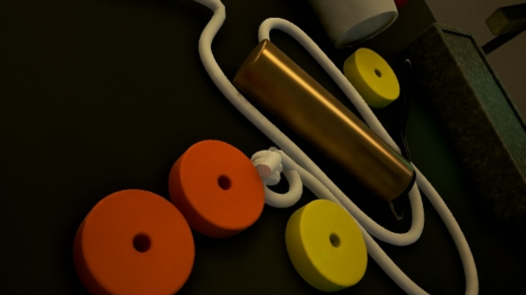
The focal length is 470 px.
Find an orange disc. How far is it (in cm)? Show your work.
Location: (217, 181)
Endpoints: (186, 150), (246, 227)
Size in pixels = sqrt((246 - 186)**2 + (227 - 150)**2) = 98 px
Physical size ~ 3.3 cm
Distance = focal length * physical size / size in pixels = 470 * 3.3 / 98 = 15.8 cm
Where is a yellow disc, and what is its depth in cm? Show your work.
Location: (328, 240)
Endpoints: (305, 205), (346, 287)
Size in pixels = sqrt((346 - 305)**2 + (287 - 205)**2) = 92 px
Physical size ~ 3.3 cm
Distance = focal length * physical size / size in pixels = 470 * 3.3 / 92 = 16.9 cm
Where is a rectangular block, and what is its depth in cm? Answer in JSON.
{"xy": [490, 143], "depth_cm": 26.6}
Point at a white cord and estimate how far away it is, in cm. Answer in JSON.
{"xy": [265, 162], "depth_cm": 17.3}
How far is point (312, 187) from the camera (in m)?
0.199
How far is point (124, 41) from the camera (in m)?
0.184
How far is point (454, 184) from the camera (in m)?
0.270
